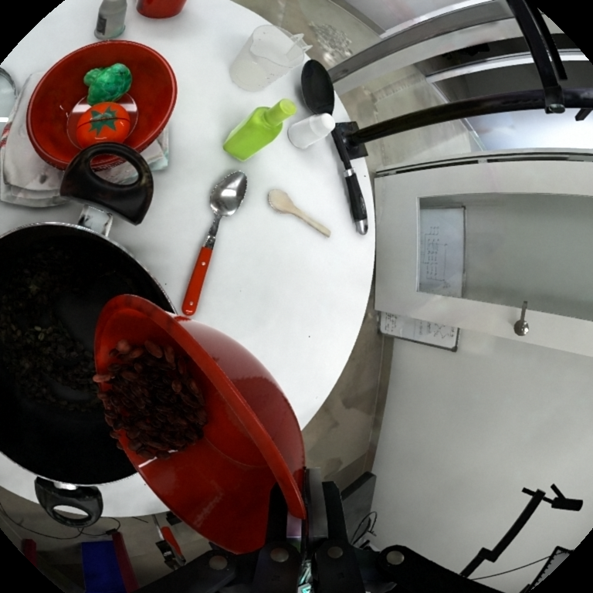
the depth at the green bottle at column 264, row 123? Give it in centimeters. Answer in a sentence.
The picture puts the green bottle at column 264, row 123 at a depth of 23.5 centimetres.
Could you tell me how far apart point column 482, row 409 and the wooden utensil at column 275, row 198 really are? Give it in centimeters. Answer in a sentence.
The Euclidean distance from point column 482, row 409 to the wooden utensil at column 275, row 198 measures 174.4 centimetres.
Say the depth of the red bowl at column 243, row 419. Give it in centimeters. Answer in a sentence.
Relative to the camera, the red bowl at column 243, row 419 sits at a depth of 6.8 centimetres.
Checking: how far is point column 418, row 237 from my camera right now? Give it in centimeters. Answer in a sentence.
The estimated depth of point column 418, row 237 from the camera is 142.1 centimetres.
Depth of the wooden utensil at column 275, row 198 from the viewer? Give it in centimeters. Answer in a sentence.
By my estimate, the wooden utensil at column 275, row 198 is 35.5 centimetres from the camera.
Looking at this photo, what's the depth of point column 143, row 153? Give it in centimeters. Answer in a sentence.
The camera is separated from point column 143, row 153 by 23.1 centimetres.
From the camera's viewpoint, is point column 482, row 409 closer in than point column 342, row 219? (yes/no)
No
